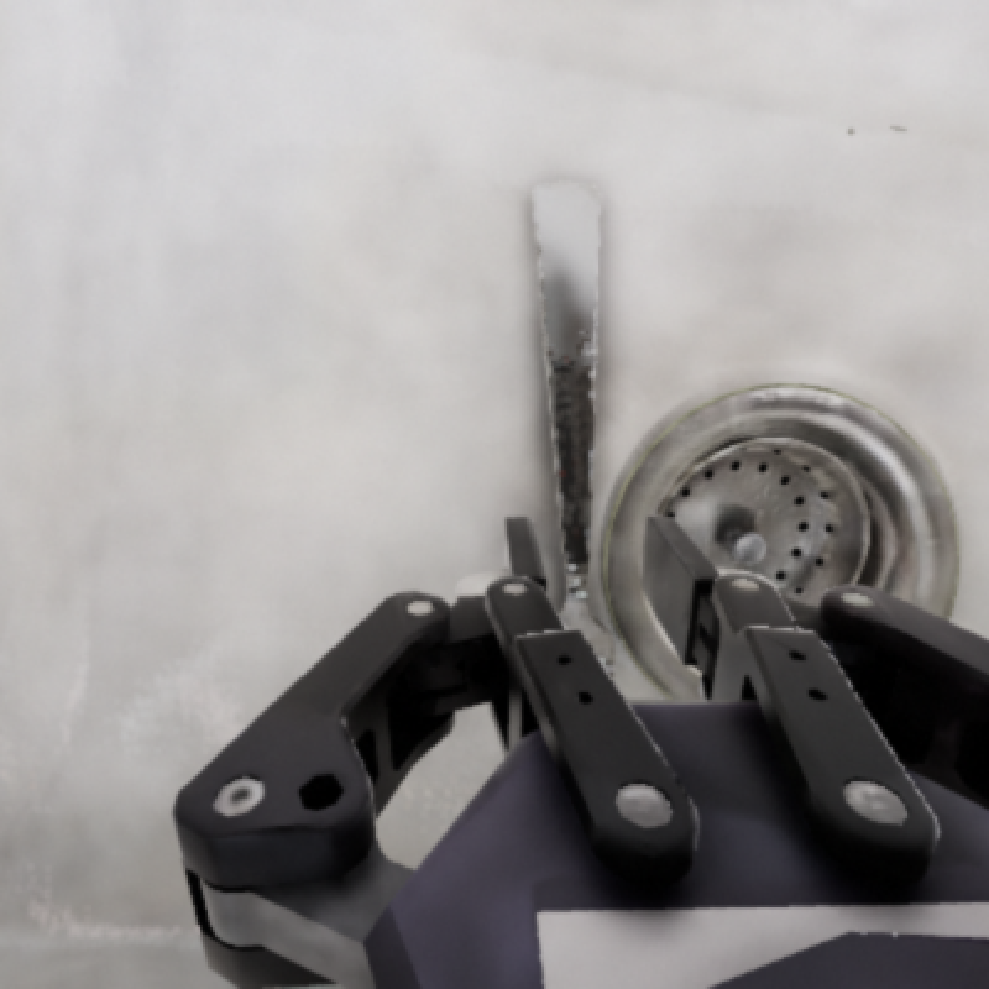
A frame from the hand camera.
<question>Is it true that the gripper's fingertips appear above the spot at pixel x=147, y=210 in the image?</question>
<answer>Nope.</answer>
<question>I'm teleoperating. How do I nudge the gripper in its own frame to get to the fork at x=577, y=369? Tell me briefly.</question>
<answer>Shift 0.1 centimeters right, 4.4 centimeters up and 3.4 centimeters forward.</answer>
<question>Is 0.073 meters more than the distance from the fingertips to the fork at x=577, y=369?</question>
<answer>Yep.</answer>
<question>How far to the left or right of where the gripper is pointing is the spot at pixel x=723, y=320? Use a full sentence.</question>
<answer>The horizontal offset in the image from the tool tip to the spot at pixel x=723, y=320 is 4.9 centimeters right.</answer>
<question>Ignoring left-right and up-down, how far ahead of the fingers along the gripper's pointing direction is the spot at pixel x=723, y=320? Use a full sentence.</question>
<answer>Looking down the gripper's axis, the fingertips are behind the spot at pixel x=723, y=320 by 4.9 centimeters.</answer>
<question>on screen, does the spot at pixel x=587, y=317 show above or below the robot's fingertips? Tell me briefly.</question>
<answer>The spot at pixel x=587, y=317 appears above the robot's fingertips in the photo.</answer>
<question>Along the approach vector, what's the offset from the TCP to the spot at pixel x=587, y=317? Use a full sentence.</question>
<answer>To be level with the spot at pixel x=587, y=317, the gripper must still advance 4.0 centimeters.</answer>
